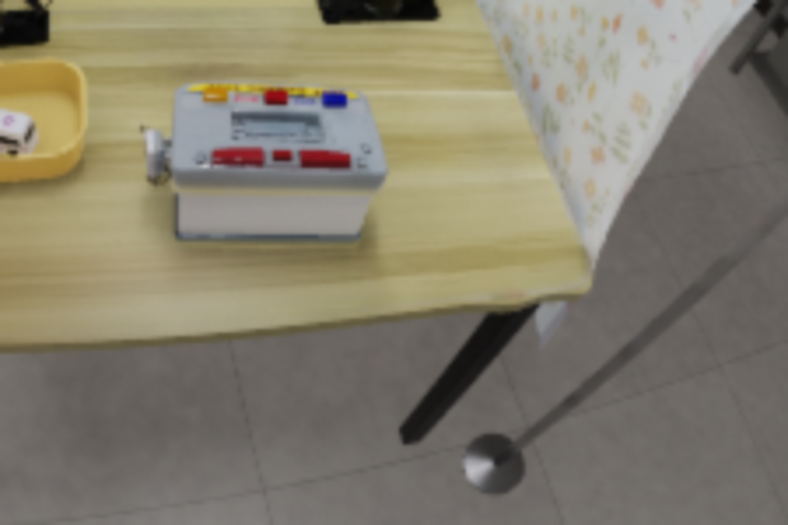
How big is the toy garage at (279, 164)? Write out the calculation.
True span ≈ 23.3 cm
Endpoints: (165, 164), (384, 164)
Apparent span = 384 − 165 = 219 px
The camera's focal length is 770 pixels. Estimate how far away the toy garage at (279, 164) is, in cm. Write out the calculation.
Depth = focal length × true span / apparent span = 770 × 23.3 / 219 = 81.9 cm
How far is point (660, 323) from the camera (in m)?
0.985
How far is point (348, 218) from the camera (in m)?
0.892
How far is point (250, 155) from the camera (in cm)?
78.3
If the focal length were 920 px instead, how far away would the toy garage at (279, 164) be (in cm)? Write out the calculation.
Depth = focal length × true span / apparent span = 920 × 23.3 / 219 = 97.9 cm
